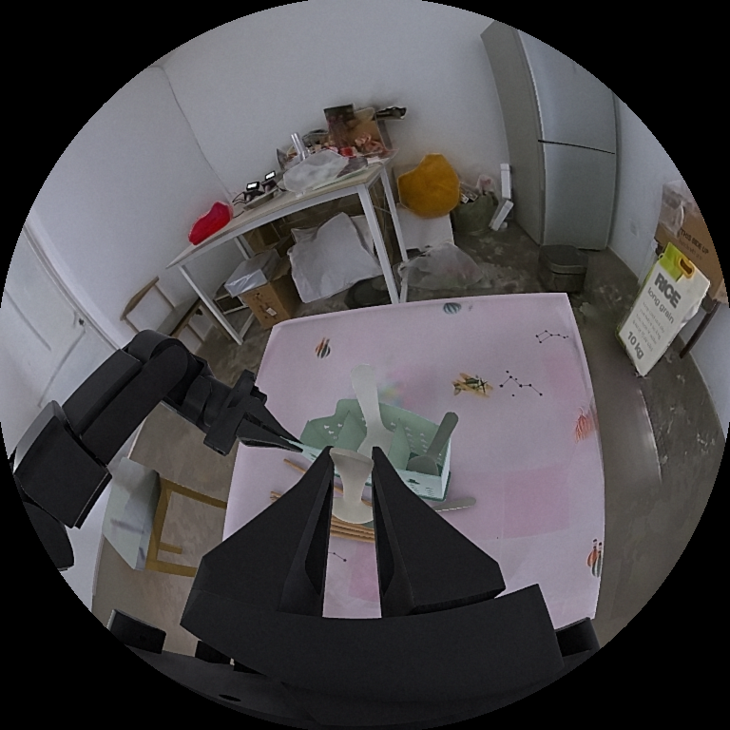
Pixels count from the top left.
> I'd like the distance from the camera to the white plastic bag at [326, 168]. Tell me briefly.
Close to 73.8 cm.
> I'd like the distance from the camera to the off-white spoon at [355, 465]. Tell me briefly.
Close to 9.2 cm.
> I'd like the distance from the camera to the surface at [294, 207]. Tell me briefly.
Close to 83.5 cm.
